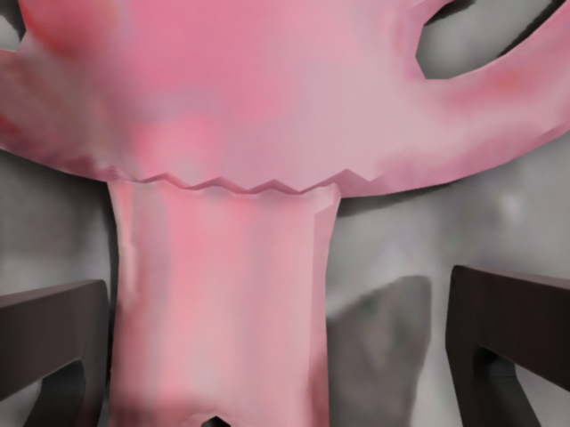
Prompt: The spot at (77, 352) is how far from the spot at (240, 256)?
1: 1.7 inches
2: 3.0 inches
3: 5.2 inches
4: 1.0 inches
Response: 4: 1.0 inches

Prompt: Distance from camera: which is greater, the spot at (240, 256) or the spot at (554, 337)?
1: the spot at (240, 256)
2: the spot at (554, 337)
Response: 1: the spot at (240, 256)

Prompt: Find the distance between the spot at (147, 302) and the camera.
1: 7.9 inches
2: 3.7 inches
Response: 2: 3.7 inches

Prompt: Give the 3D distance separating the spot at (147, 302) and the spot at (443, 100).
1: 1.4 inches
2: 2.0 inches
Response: 2: 2.0 inches

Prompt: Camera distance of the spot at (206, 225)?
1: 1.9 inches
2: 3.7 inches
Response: 2: 3.7 inches

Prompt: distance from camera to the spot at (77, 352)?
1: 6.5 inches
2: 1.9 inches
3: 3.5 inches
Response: 3: 3.5 inches

